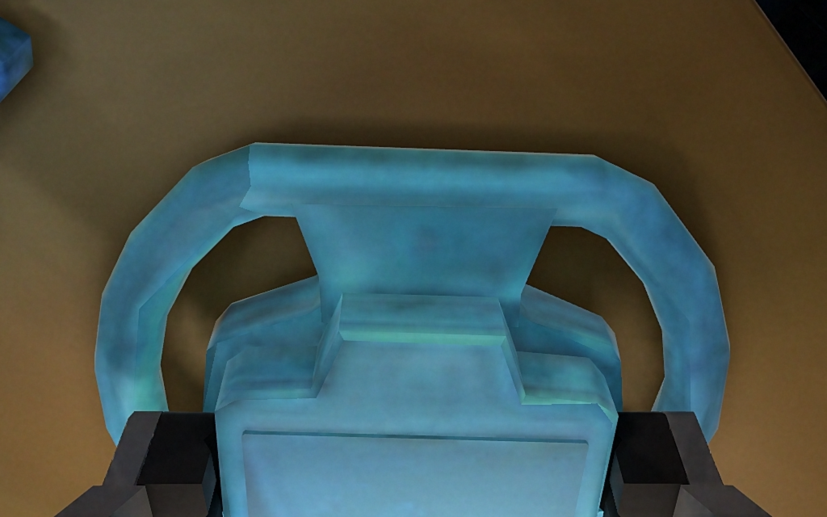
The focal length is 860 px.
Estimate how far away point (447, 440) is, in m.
0.13
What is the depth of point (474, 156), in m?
0.13
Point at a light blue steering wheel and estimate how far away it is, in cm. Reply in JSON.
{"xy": [413, 245], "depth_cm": 12.7}
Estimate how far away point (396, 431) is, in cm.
12.9
